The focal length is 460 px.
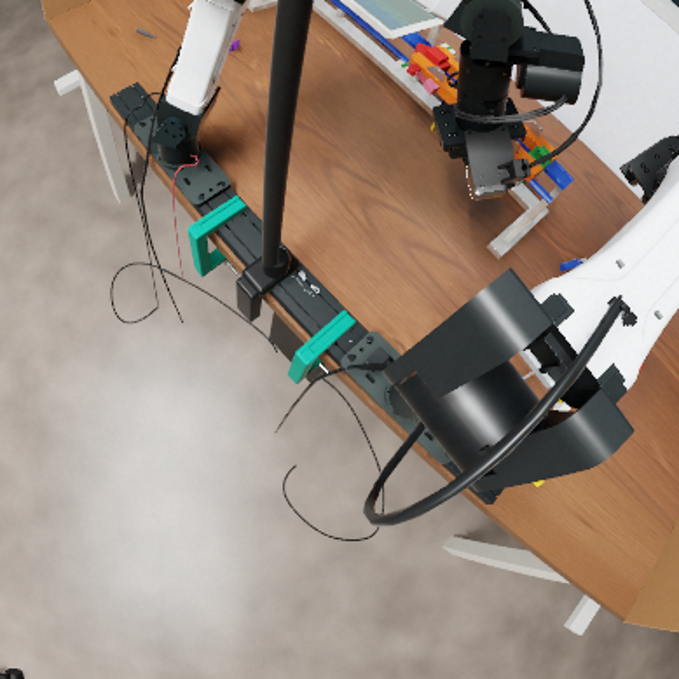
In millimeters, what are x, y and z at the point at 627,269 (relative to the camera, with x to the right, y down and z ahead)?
(129, -27, 177)

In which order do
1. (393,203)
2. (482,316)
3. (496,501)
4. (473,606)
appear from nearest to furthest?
(482,316) < (496,501) < (393,203) < (473,606)

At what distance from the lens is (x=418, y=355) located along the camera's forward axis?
0.22m

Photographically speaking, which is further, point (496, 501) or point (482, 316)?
point (496, 501)

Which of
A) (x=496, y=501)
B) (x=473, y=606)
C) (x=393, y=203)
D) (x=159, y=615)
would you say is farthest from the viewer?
(x=473, y=606)

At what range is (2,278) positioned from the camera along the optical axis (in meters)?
1.24

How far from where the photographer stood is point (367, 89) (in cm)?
80.4

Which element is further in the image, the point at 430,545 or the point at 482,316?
the point at 430,545

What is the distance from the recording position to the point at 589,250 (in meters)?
0.80

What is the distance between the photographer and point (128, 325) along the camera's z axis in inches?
51.38

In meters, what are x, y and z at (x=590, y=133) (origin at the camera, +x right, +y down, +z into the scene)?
(0.579, -0.460, 0.870)

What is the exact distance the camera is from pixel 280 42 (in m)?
0.25

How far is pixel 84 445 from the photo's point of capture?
117.9 cm

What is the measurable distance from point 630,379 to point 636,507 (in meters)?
0.67

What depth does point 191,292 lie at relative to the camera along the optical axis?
137.6 cm

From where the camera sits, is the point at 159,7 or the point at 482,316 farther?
the point at 159,7

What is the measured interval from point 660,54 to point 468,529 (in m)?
1.37

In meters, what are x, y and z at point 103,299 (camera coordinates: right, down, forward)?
(-0.735, -0.096, 1.309)

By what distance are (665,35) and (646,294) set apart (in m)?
0.84

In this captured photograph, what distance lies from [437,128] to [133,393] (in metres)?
1.13

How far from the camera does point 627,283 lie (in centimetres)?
17.5

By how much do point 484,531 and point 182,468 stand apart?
91.5cm

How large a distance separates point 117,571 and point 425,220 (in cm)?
121.3
